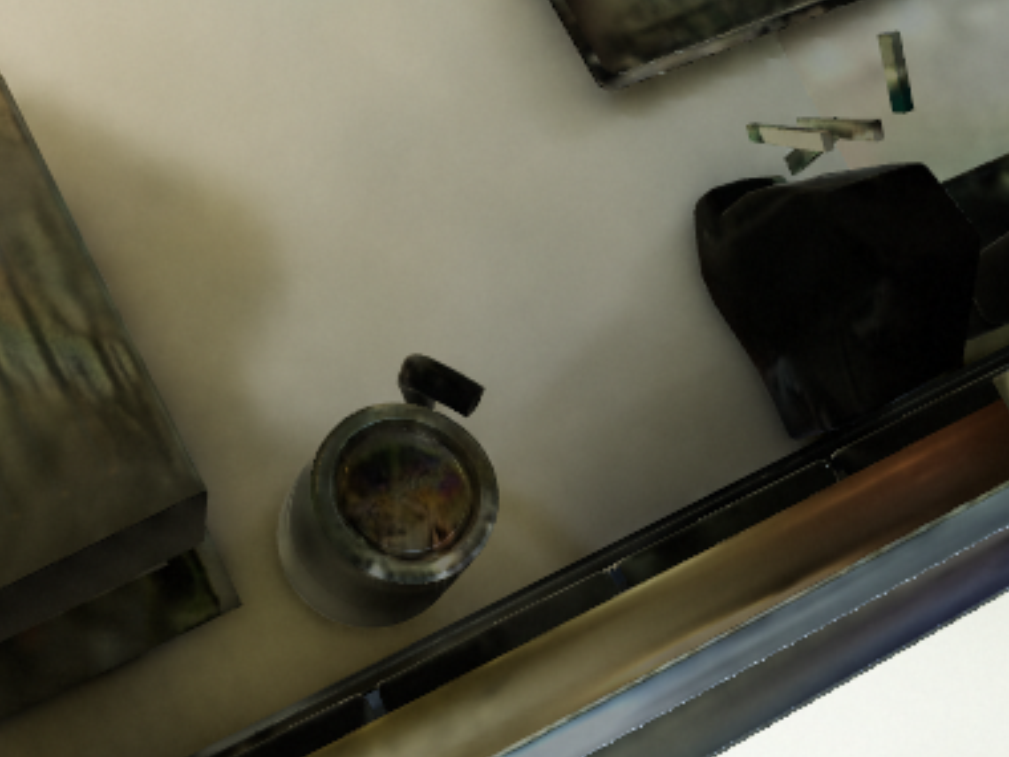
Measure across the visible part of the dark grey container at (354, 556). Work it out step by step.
Physical span ≈ 12.8 cm
Opposite edges: (330, 430), (466, 566)
Span in the image = √((466 − 330)² + (566 − 430)²) = 192 px
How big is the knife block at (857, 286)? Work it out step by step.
Physical span ≈ 17.8 cm
Opposite edges: (798, 181), (913, 387)
Span in the image = √((913 − 798)² + (387 − 181)²) = 236 px
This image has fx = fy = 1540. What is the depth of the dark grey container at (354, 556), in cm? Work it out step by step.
Depth = focal length × physical span ÷ span in the image = 1540 × 12.8 ÷ 192 = 102.7 cm
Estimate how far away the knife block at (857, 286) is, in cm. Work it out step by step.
Depth = focal length × physical span ÷ span in the image = 1540 × 17.8 ÷ 236 = 116.2 cm
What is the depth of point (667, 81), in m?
1.36
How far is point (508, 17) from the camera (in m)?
1.34
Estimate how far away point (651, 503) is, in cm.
125.2
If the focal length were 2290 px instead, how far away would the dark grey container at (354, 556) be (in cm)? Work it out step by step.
Depth = focal length × physical span ÷ span in the image = 2290 × 12.8 ÷ 192 = 152.7 cm
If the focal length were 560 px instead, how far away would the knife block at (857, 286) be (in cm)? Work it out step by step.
Depth = focal length × physical span ÷ span in the image = 560 × 17.8 ÷ 236 = 42.2 cm
